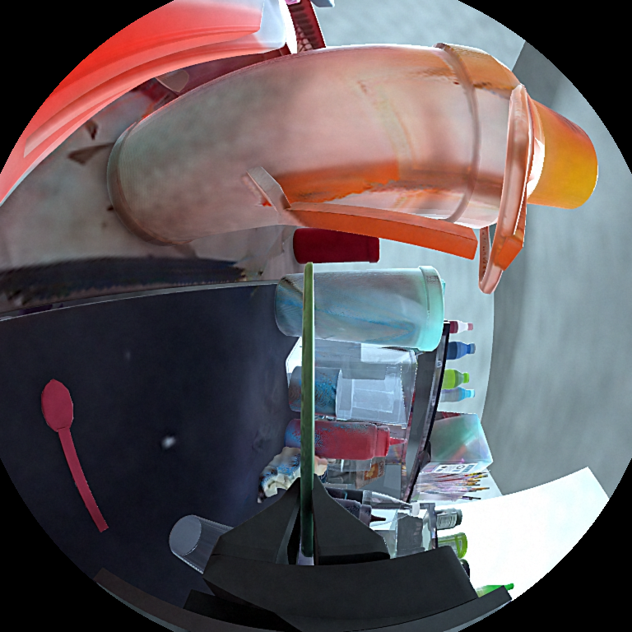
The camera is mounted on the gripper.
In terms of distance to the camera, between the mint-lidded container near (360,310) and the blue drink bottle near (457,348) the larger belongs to the blue drink bottle.
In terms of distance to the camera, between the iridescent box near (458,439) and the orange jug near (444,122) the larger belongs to the iridescent box.
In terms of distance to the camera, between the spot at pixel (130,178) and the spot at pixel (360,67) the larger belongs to the spot at pixel (130,178).
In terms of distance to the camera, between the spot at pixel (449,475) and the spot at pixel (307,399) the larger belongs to the spot at pixel (449,475).
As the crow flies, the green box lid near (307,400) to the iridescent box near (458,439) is 24.5 inches.
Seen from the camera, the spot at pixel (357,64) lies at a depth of 2.5 inches.
